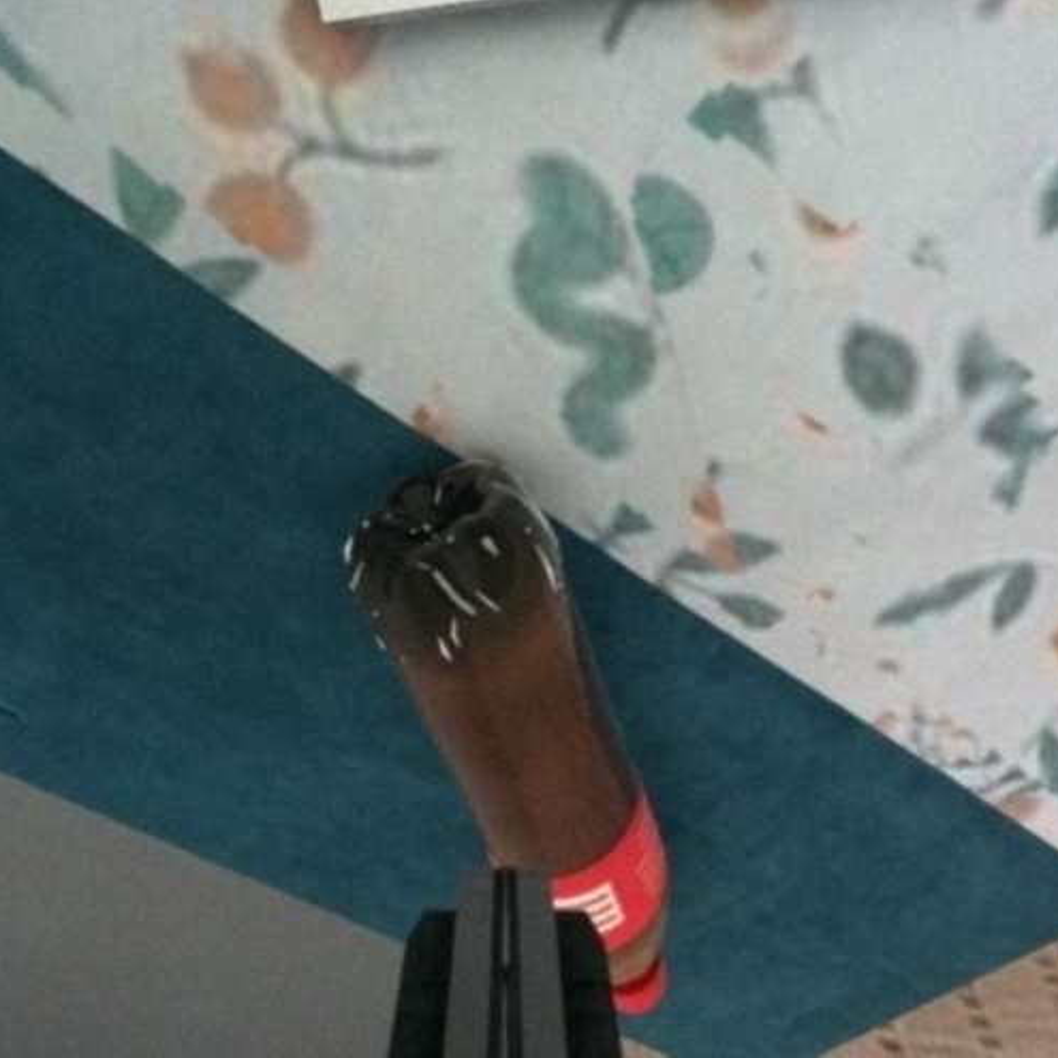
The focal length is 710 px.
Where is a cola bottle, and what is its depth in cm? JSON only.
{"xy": [434, 541], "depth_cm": 17.6}
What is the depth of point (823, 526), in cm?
22.8
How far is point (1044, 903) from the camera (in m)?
0.329
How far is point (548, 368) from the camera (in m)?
0.203
